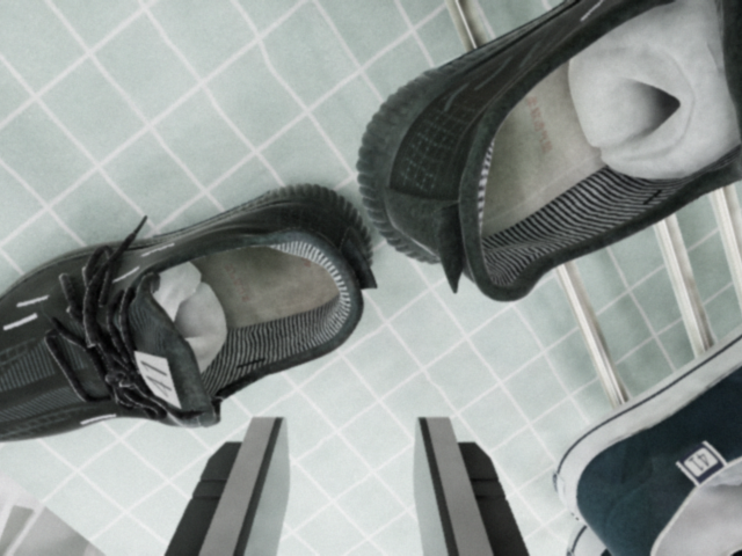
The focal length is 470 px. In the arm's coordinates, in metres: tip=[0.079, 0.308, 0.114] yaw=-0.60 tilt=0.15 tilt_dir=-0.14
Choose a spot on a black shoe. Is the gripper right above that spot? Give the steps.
Black shoe: at (242, 301)
Where the gripper would land: (313, 259)
Error right in the image ≈ -0.043 m
Error up in the image ≈ -0.026 m
Image right, in the arm's axes = (cos(yaw), sin(yaw)) = (cos(-0.60), sin(-0.60)) = (0.825, -0.565)
Image up, in the arm's axes = (-sin(yaw), cos(yaw)) = (0.565, 0.825)
Move = error right × image right + error up × image up = -0.043 × (0.825, -0.565) + (-0.026) × (0.565, 0.825) = (-0.050, 0.003) m
Target = tip + move = (0.079, 0.308) + (-0.050, 0.003) = (0.029, 0.311) m
Length of the move = √((-0.050)² + 0.003²) = 0.050 m
Lined up (within 0.02 m)? 0.050 ≥ 0.02, so no
